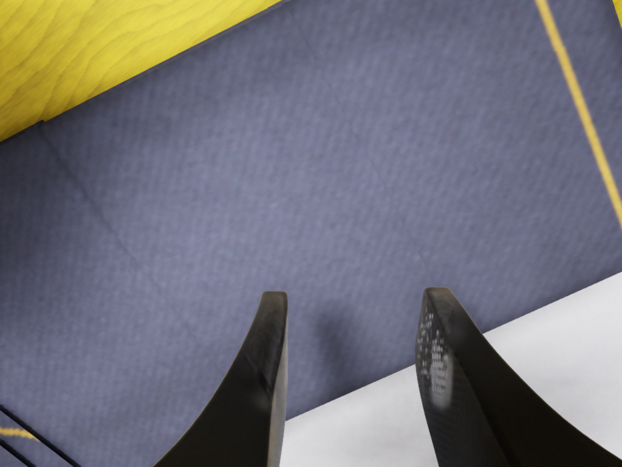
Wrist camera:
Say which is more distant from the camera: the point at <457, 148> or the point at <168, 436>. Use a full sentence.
Comparing the point at <168, 436> and the point at <457, 148>, the more distant object is the point at <168, 436>.
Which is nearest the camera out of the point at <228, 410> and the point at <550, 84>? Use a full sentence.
Of the point at <228, 410> and the point at <550, 84>, the one in front from the camera's view is the point at <228, 410>.
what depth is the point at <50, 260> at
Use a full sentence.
Measured from the camera, the point at <50, 260> is 16.6 cm away.
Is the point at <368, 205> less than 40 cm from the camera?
yes
